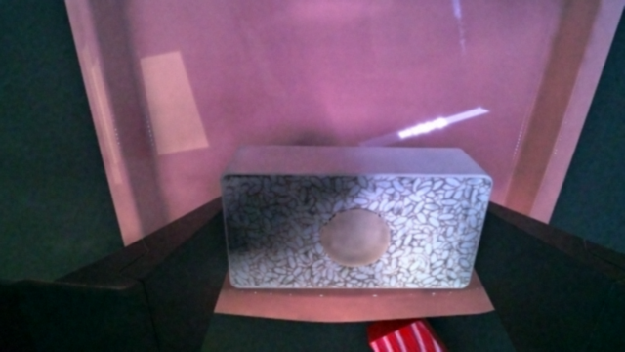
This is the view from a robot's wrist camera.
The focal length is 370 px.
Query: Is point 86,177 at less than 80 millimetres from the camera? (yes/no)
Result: no
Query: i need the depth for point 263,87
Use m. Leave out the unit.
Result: 0.119
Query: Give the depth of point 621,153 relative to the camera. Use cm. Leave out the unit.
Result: 13.1
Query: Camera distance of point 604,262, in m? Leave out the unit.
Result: 0.068
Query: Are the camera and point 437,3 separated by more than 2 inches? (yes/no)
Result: yes
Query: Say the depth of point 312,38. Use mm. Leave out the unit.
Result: 113
